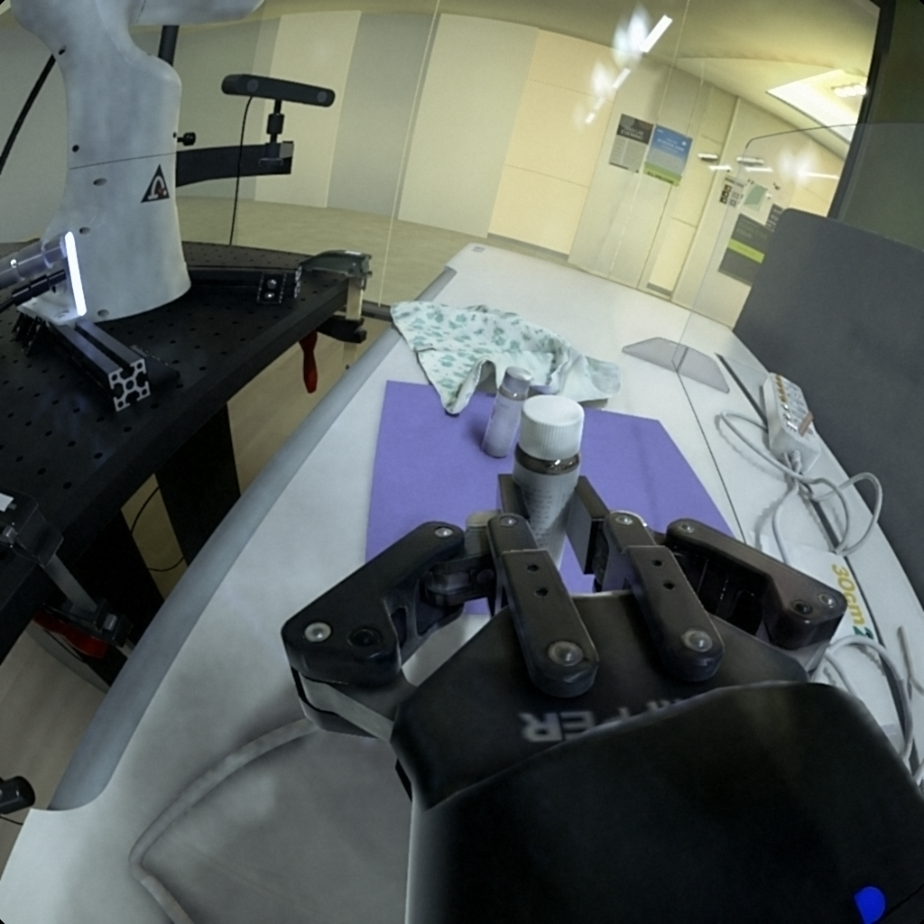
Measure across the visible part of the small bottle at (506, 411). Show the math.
Physical size ~ 7.9 cm
Opposite edges: (492, 457), (521, 367)
Size in the image = sqrt((521 - 492)**2 + (457 - 367)**2) = 95 px
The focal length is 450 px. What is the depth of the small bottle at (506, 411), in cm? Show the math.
Distance from the camera = focal length * physical size / size in the image = 450 * 7.9 / 95 = 37.4 cm
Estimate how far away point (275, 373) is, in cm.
174.0
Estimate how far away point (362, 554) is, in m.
0.276
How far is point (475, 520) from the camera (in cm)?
13.6
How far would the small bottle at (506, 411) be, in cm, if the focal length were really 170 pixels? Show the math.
Distance from the camera = focal length * physical size / size in the image = 170 * 7.9 / 95 = 14.1 cm
